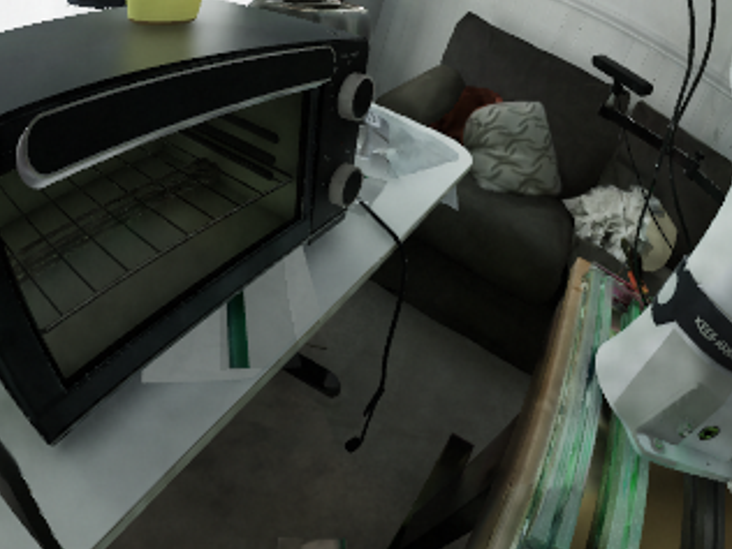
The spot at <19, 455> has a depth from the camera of 199 mm.
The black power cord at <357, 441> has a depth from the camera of 713 mm.
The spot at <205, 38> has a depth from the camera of 236 mm.
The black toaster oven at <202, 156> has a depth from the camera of 243 mm.
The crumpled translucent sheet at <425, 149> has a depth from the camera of 653 mm.
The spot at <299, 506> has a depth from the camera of 903 mm.
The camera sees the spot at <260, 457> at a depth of 970 mm.
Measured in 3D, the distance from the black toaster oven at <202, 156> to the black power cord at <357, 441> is 602 mm.
